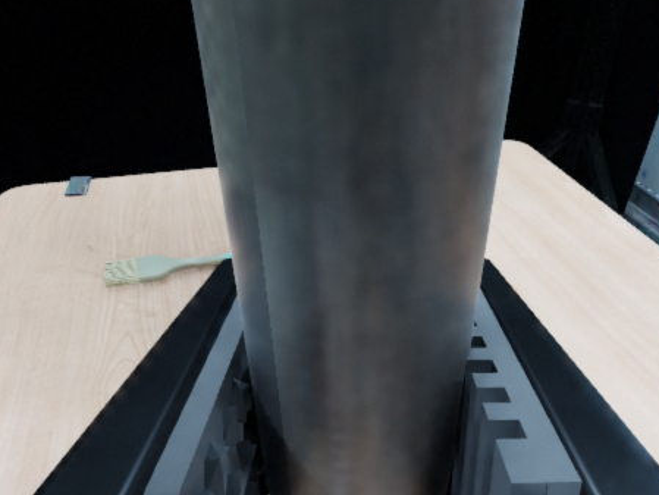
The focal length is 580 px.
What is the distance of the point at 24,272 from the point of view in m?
0.506

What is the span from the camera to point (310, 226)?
32 mm

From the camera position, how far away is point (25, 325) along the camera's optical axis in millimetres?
446

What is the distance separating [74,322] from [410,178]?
0.462m

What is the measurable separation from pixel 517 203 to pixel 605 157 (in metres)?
1.131

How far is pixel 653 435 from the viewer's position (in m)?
0.332

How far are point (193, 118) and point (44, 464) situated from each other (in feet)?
4.638

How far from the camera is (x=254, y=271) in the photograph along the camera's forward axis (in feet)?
0.121

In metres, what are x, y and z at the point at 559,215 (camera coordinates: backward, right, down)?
(-0.574, 0.234, -0.032)

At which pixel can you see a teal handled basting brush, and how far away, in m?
(132,269), 0.492 m

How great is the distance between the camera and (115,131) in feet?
5.418

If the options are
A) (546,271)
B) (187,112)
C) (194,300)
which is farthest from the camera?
(187,112)

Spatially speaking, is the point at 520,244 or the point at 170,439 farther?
the point at 520,244

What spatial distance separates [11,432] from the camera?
0.358 meters

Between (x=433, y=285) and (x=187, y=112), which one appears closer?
(x=433, y=285)

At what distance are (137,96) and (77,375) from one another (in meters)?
1.338

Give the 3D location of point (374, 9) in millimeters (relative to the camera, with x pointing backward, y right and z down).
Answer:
(-26, 2, -10)

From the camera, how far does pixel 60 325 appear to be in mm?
445
